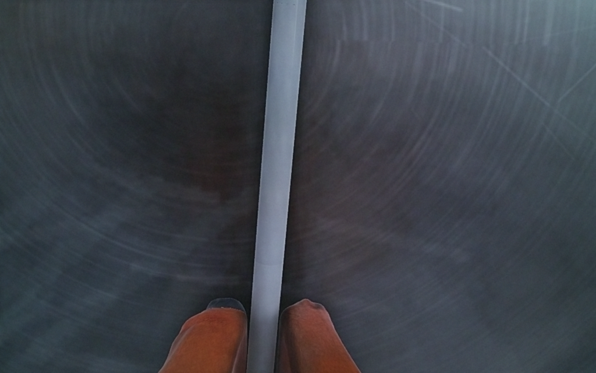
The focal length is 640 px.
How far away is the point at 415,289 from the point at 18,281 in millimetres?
81

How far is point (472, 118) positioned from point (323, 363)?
54mm

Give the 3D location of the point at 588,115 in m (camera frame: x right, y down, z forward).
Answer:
(0.054, -0.013, 0.120)

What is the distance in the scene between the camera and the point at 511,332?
0.457ft

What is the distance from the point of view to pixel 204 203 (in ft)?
0.411

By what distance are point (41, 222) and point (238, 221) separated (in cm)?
3.8

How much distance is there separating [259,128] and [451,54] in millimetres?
37

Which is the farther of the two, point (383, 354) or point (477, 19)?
point (383, 354)

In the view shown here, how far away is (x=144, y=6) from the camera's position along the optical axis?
111 millimetres

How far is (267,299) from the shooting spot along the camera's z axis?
10.9 cm

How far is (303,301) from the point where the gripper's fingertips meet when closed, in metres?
0.013

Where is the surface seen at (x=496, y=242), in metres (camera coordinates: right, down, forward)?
(0.040, 0.011, 0.131)

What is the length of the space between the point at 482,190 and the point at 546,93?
2.2 centimetres

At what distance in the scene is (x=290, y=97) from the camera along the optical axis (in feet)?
0.322

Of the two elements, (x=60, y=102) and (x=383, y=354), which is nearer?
(x=60, y=102)

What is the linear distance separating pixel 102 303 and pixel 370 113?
2.65 inches

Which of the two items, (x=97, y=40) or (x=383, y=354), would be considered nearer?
(x=97, y=40)

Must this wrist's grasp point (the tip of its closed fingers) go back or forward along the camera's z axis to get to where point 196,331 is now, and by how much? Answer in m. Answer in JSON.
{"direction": "back", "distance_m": 0.020}

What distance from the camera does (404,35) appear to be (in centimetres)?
11.4

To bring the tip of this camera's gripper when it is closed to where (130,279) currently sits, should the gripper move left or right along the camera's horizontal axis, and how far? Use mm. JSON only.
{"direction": "left", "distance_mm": 27}

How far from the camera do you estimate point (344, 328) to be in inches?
5.42

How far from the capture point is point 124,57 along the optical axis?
4.48 inches

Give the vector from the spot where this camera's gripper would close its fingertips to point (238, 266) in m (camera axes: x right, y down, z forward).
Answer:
(-0.005, -0.013, 0.009)

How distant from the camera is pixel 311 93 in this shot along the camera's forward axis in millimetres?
117

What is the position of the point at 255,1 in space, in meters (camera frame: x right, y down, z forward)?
(-0.007, -0.032, 0.111)
